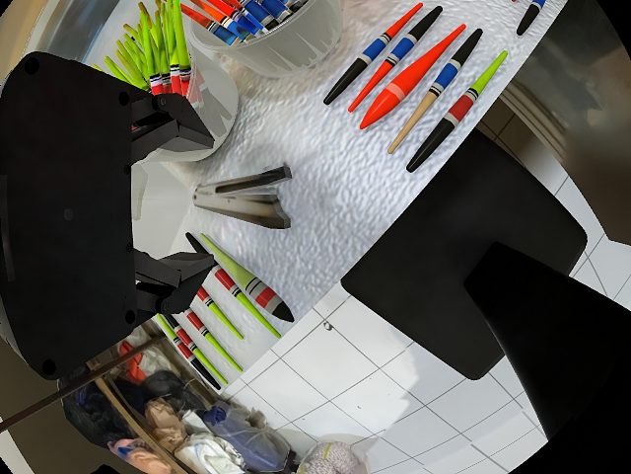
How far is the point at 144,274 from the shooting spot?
0.091 metres

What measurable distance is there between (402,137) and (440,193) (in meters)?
0.506

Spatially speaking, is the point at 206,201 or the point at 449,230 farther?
the point at 449,230

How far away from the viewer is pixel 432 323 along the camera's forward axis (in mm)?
639

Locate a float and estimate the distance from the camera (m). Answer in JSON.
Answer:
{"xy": [445, 76], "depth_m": 0.138}

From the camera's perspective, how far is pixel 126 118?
0.061 m

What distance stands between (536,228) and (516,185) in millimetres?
128

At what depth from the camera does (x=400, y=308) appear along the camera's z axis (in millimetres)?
663

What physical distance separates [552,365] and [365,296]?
0.522 metres

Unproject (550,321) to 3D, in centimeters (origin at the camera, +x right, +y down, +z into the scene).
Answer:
(30.0, 10.7, 23.1)

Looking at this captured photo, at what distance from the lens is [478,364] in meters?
0.605

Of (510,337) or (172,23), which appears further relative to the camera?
(510,337)

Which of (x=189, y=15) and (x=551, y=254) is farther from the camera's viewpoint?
(x=551, y=254)

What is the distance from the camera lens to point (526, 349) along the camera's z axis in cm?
24.5

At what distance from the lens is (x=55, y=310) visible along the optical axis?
4.0 cm

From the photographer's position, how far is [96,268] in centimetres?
5.5

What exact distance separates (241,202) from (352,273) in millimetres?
539

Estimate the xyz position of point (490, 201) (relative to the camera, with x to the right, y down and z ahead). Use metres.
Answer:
(0.434, -0.087, 0.555)
